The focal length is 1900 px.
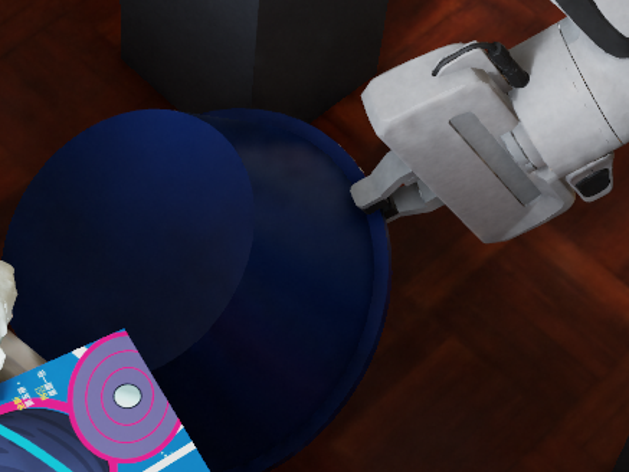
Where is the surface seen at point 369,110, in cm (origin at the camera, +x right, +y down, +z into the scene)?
(3.3, -7.6, 114.2)

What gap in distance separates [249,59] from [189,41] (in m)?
0.071

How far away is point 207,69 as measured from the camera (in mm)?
1382

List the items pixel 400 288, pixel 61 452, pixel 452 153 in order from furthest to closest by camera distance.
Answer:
pixel 400 288
pixel 452 153
pixel 61 452

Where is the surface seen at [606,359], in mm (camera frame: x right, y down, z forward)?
(212, 89, 1366)

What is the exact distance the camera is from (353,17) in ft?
4.571

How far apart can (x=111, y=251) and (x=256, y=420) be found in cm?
13.8

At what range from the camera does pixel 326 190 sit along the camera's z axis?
1211mm

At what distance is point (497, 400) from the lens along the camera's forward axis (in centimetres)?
134.0

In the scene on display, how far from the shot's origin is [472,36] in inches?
59.92

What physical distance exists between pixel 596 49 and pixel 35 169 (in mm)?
470

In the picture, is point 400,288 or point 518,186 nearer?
point 518,186

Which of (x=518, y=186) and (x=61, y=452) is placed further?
(x=518, y=186)

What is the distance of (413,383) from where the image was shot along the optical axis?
52.88 inches

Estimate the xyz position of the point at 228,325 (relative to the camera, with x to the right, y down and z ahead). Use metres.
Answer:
(-0.051, 0.054, 1.135)

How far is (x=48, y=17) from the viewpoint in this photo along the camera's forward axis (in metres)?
1.499

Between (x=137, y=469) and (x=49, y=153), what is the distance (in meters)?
0.636

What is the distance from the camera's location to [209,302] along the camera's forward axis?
1.136m

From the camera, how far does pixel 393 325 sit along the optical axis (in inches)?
53.86

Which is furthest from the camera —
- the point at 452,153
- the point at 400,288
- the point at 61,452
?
the point at 400,288

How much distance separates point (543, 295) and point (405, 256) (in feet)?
0.347

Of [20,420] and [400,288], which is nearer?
[20,420]

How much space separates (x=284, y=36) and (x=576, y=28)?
0.248m
